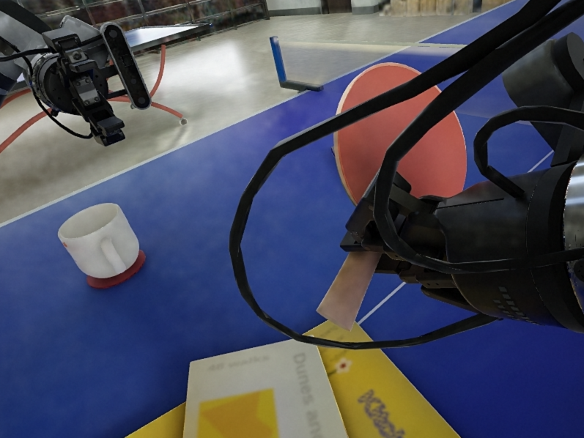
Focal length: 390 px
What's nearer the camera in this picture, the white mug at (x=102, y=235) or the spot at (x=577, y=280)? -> The spot at (x=577, y=280)
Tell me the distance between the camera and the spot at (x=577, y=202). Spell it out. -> One hundred thirty-six millimetres
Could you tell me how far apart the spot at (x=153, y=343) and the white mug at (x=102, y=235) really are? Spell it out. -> One hundred seventy-seven millimetres
